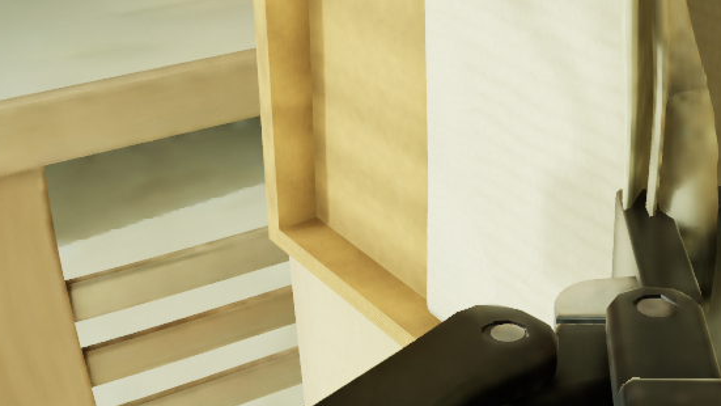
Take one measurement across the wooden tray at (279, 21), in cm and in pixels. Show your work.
True span ~ 1.8 cm
Endpoints: (255, 22), (308, 20)
Span in pixels = sqrt((308 - 255)**2 + (22 - 20)**2) = 53 px
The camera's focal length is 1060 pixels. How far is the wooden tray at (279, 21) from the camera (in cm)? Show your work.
Depth = focal length * true span / span in pixels = 1060 * 1.8 / 53 = 36.0 cm
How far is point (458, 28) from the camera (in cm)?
29.9
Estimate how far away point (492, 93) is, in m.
0.29
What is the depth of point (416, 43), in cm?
32.8
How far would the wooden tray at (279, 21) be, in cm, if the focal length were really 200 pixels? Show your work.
Depth = focal length * true span / span in pixels = 200 * 1.8 / 53 = 6.8 cm
